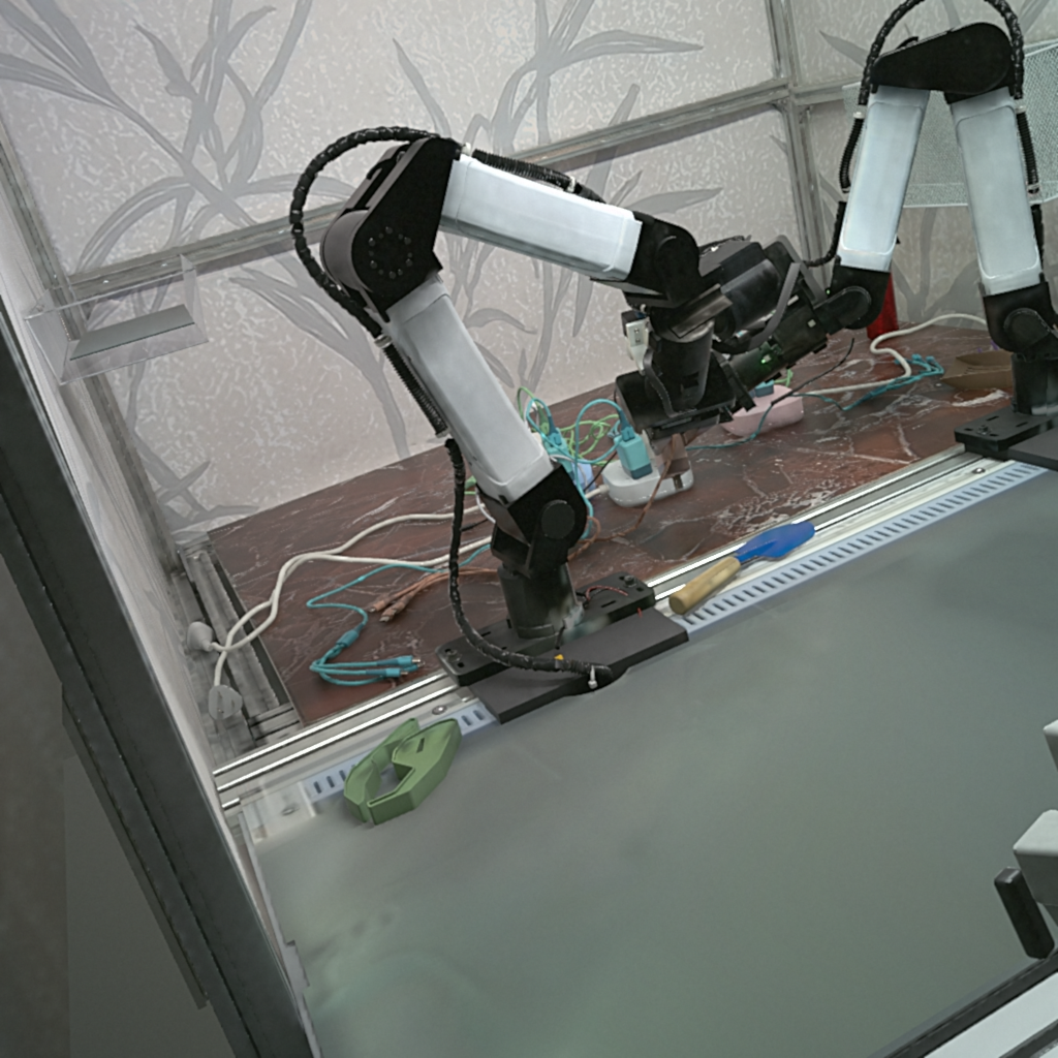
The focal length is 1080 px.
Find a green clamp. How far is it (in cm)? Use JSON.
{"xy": [431, 759], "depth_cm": 83.6}
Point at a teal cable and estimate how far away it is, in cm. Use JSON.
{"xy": [389, 673], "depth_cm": 100.7}
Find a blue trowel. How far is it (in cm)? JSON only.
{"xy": [761, 546], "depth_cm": 105.5}
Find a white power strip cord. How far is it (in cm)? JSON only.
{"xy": [199, 640], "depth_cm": 126.8}
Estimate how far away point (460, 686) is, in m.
0.939
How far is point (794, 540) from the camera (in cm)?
106.1
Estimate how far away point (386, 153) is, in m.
0.864
